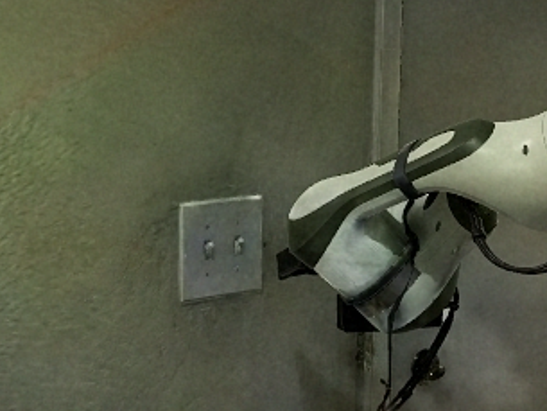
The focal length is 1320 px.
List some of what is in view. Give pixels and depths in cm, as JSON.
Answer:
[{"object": "switch plate", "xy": [230, 280], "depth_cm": 168.6}]

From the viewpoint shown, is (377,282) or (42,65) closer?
(377,282)

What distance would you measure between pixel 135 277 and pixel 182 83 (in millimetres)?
242

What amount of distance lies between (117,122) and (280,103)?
0.24 metres

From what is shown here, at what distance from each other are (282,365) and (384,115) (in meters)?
0.36

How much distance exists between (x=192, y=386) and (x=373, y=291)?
43.3 centimetres

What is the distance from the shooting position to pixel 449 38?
1863mm

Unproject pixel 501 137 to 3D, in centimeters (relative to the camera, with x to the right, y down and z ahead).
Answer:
(20.8, -6.2, 121.1)

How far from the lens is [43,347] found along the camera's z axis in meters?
1.54

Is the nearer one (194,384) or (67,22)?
(67,22)

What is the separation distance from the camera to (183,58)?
1.60m

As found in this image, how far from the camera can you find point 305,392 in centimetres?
179.6

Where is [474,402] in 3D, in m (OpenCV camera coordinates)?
(0.304, 0.298, 2.004)

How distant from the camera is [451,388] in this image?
1968 millimetres

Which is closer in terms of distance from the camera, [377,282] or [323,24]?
[377,282]

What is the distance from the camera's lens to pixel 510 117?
6.435ft

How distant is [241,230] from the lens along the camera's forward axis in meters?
1.69

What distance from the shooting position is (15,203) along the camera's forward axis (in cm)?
148.7
